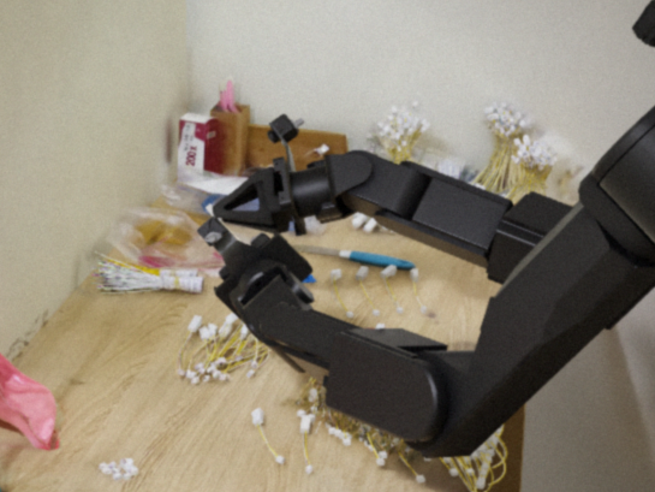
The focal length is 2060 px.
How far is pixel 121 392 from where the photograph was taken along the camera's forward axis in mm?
2432

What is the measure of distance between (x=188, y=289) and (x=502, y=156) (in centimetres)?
58.9

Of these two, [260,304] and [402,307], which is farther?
[402,307]

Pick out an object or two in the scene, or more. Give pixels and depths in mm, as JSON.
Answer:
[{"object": "red box", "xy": [192, 126], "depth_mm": 3043}]

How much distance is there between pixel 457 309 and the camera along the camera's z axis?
268.2cm

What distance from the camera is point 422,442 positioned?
2.037m

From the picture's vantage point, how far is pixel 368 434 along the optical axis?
2.334 metres

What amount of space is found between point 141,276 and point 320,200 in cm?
36.3

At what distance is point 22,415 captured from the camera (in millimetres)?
2291

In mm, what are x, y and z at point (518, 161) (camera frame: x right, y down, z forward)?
(265, -117, 2859)

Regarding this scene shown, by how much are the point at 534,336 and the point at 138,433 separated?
59.2 cm

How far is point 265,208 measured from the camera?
245.1 cm

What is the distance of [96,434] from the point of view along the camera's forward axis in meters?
2.328

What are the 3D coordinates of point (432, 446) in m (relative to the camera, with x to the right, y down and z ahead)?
(0.103, 0.198, 2.027)

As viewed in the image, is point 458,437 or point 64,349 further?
point 64,349

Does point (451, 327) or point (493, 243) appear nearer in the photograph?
point (493, 243)

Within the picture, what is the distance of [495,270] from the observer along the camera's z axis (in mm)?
2386

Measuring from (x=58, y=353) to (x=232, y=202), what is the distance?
0.949 feet
